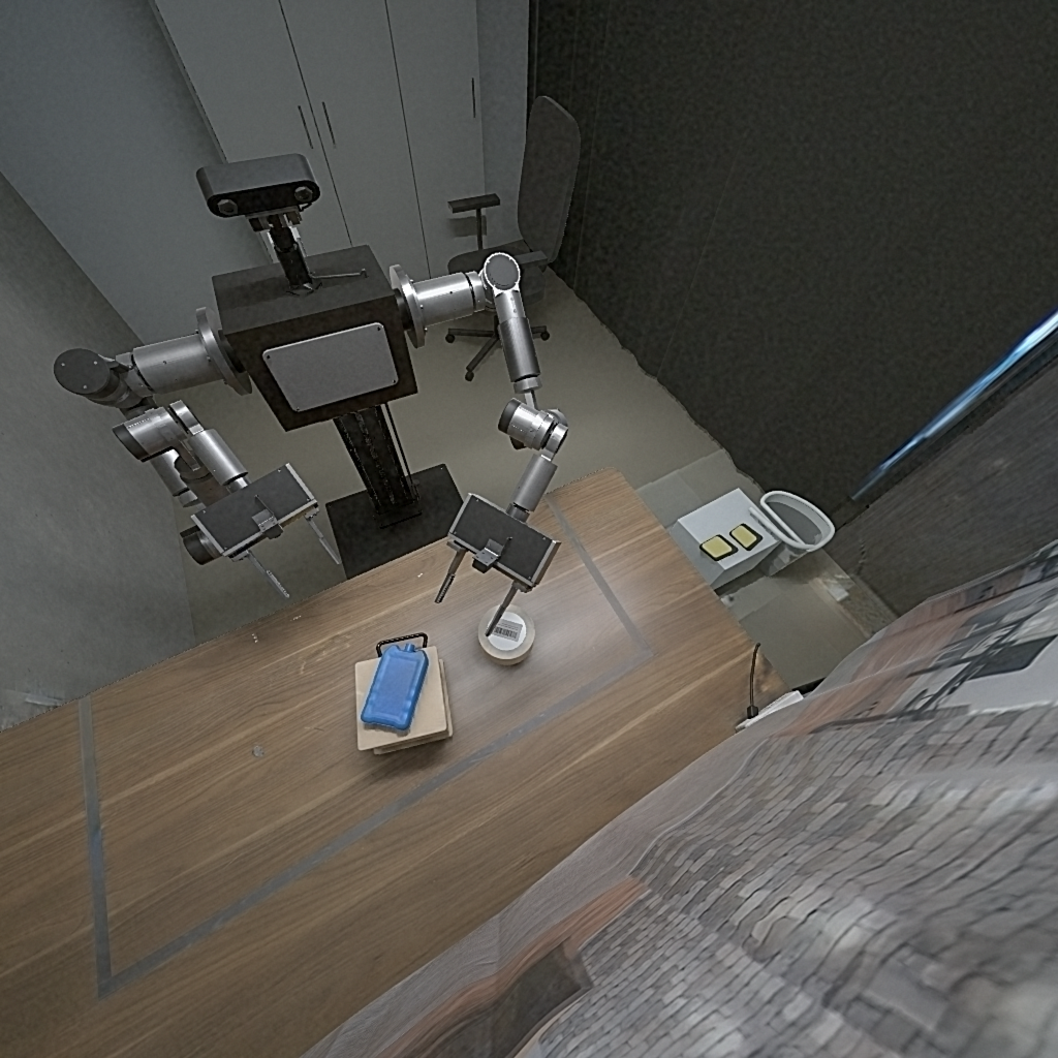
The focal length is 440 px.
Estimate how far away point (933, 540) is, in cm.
164.8
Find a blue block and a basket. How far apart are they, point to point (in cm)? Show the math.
Blue block: at (380, 707), depth ≈ 75.5 cm
Basket: at (800, 517), depth ≈ 189.5 cm
Offset in the image plane ≈ 145.0 cm
Depth offset = 189.5 − 75.5 = 114.0 cm
Distance = √(offset in the image plane² + depth offset²) = √(145.0² + 114.0²) = 184.4 cm
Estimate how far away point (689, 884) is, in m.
0.39
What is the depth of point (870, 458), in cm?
168.9
